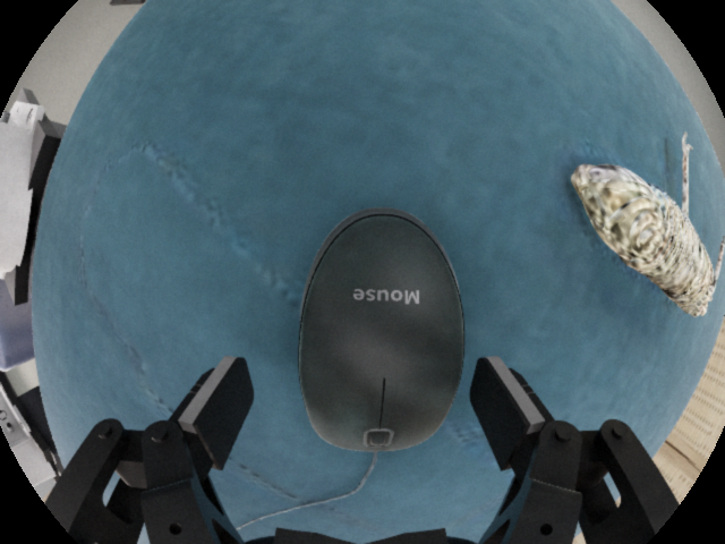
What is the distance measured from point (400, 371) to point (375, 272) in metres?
0.03

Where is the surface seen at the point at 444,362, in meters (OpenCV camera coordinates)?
(0.027, 0.030, 0.083)

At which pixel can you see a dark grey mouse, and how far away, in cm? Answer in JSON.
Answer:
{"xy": [385, 332], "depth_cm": 7.9}

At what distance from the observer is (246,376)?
0.09 m

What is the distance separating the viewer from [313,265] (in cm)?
9.5

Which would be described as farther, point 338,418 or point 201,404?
point 338,418

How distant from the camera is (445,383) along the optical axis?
0.281ft

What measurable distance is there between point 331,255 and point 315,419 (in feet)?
0.21

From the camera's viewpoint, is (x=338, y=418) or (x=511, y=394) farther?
(x=338, y=418)

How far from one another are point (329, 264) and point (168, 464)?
7.4cm

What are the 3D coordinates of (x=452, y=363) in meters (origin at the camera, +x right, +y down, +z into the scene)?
(0.030, 0.031, 0.085)

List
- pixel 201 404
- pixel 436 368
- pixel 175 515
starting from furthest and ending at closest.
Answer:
pixel 436 368 → pixel 201 404 → pixel 175 515

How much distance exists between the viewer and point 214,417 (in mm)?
63

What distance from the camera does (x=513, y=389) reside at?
0.223 feet

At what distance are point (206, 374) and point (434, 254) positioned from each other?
90mm

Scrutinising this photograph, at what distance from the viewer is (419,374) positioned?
81mm

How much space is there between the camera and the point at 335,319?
82mm

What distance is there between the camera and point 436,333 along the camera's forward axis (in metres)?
0.08
